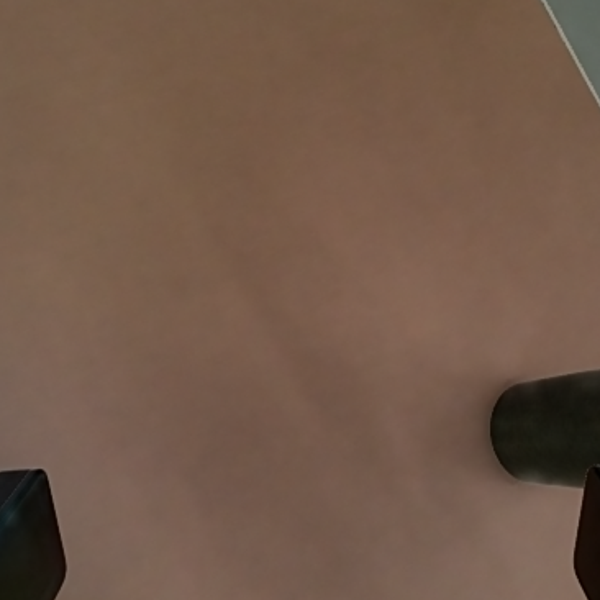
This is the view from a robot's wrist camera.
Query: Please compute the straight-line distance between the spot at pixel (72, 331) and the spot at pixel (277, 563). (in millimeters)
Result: 227 mm.
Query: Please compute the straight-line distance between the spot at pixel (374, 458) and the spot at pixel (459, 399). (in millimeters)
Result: 98 mm.
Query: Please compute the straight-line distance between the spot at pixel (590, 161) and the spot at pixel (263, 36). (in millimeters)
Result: 366 mm.
